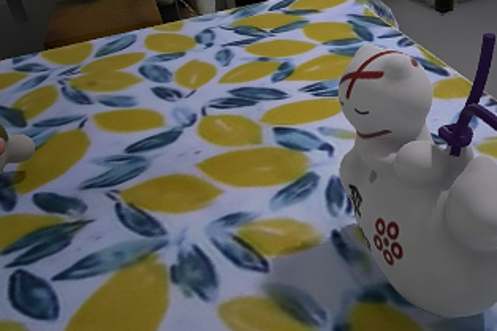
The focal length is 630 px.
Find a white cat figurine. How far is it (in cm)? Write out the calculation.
Location: (410, 197)
Edge pixels: (421, 66), (444, 316)
Size in the image = sqrt((444 - 421)^2 + (316 - 66)^2) = 251 px
Actual size: about 11.0 cm
Depth = focal length * actual size / size in the image = 630 * 11.0 / 251 = 27.6 cm
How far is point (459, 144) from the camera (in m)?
0.26
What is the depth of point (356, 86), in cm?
28.3
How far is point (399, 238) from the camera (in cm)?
27.2
